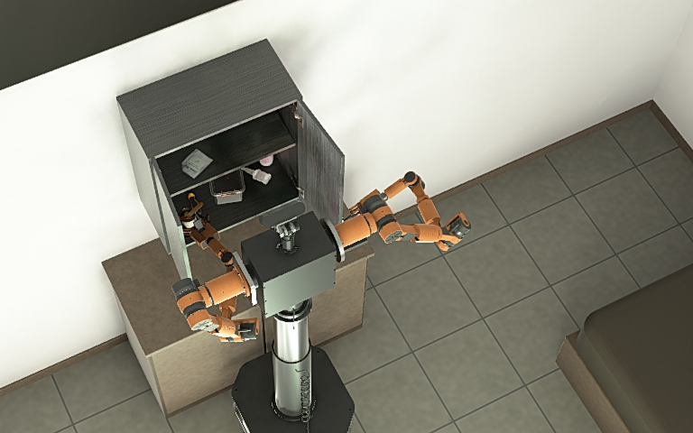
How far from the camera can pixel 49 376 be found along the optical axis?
225.46 inches

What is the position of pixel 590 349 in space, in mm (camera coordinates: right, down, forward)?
(1103, 602, 5411)

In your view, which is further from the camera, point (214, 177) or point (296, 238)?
point (214, 177)

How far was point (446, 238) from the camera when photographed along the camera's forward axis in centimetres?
443.7

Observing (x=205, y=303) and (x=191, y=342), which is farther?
(x=191, y=342)

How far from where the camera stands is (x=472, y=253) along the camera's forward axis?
6129mm

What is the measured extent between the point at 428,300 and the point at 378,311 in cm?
25.7

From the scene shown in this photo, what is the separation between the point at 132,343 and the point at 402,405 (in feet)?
4.323

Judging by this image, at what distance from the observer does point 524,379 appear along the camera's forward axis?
578.4cm

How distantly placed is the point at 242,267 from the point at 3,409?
2.169 metres

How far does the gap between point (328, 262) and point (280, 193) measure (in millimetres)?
866

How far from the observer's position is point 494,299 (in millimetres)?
5999

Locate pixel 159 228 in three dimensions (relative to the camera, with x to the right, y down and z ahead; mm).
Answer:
(-734, 48, 4691)

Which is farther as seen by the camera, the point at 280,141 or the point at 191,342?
the point at 191,342

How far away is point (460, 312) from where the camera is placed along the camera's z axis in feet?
19.541

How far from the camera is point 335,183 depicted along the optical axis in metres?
4.379

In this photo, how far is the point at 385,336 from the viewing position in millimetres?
5878
